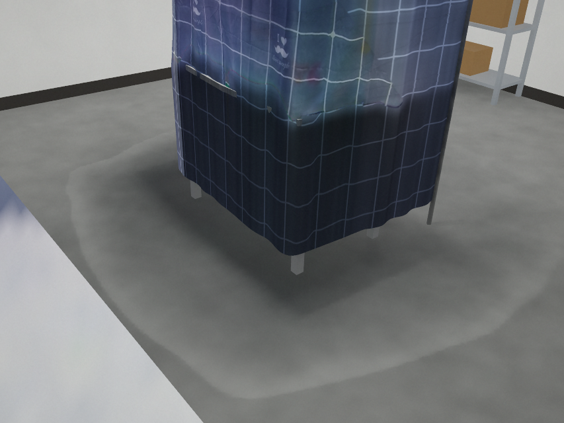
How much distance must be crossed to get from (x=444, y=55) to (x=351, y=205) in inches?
28.97

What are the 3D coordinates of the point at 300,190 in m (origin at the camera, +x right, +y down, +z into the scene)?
(0.072, -0.081, 2.217)

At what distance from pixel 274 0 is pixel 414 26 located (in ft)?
1.876

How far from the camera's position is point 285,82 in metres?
2.028

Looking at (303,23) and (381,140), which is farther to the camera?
(381,140)

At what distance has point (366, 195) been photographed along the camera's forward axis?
2.465 meters

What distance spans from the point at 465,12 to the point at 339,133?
2.490 ft

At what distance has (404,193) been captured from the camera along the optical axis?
260.5 centimetres

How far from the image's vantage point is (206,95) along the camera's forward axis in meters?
2.532

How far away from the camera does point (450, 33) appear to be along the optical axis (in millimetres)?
2331

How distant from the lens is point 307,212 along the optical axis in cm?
229.1

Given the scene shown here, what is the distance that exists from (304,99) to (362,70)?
27.7 cm

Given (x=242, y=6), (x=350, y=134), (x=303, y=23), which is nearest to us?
(x=303, y=23)

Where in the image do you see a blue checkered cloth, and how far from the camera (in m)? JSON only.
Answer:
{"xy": [222, 45], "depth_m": 2.288}

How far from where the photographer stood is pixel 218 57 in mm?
2340

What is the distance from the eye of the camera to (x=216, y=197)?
2.737 m

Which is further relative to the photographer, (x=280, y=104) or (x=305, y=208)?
(x=305, y=208)

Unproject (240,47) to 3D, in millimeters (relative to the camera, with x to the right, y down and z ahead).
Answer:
(-159, -627, 2182)
